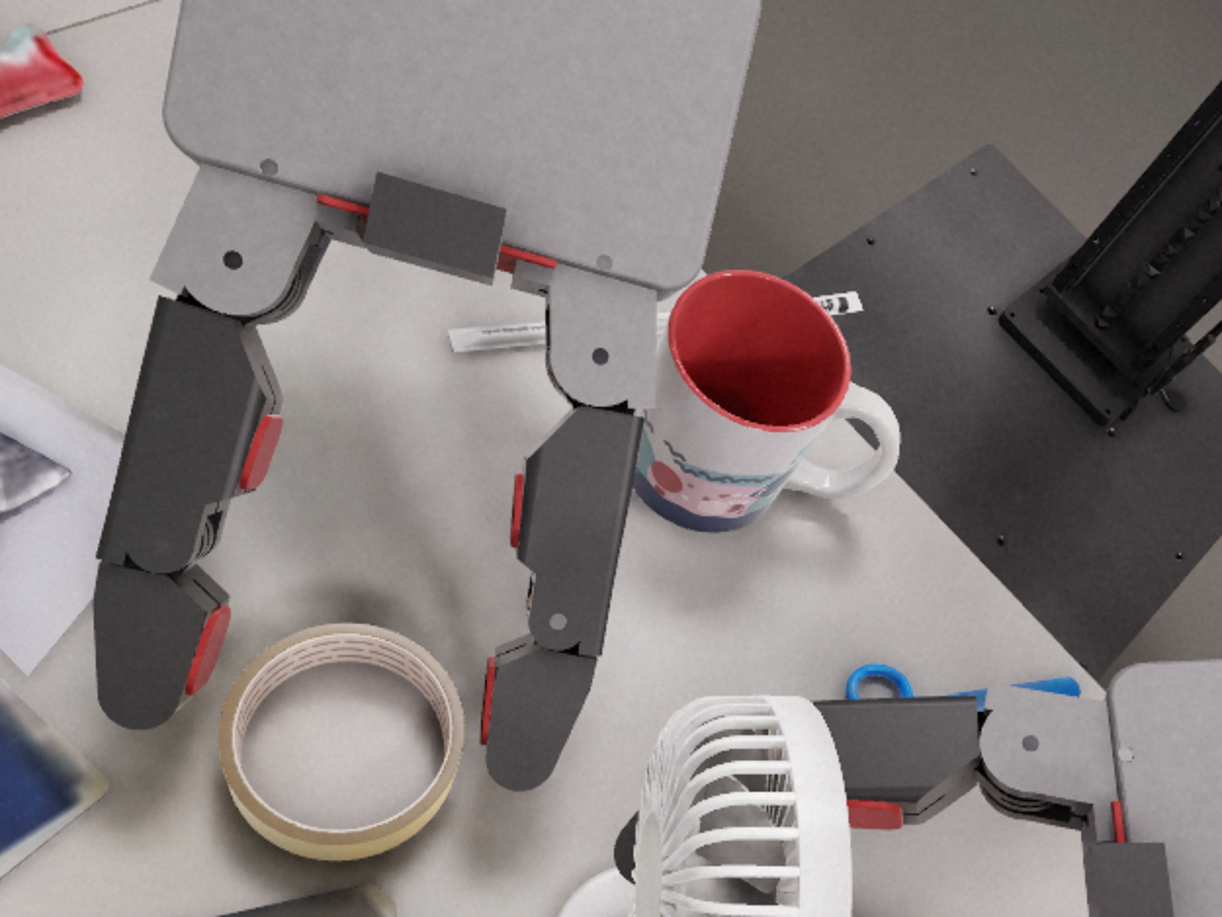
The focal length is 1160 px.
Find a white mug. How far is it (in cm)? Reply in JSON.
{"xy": [738, 403], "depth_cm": 57.7}
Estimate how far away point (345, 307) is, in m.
0.535
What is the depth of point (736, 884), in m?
0.302
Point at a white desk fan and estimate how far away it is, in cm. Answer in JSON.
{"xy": [773, 914], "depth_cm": 26.9}
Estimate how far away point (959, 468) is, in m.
1.174
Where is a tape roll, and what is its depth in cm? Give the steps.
Position in the image: (276, 665)
Opposite edges: (219, 742), (462, 742)
Size in the image = 462 - 219 = 243 px
Physical size ~ 8.5 cm
Depth = focal length * physical size / size in the image = 1160 * 8.5 / 243 = 40.6 cm
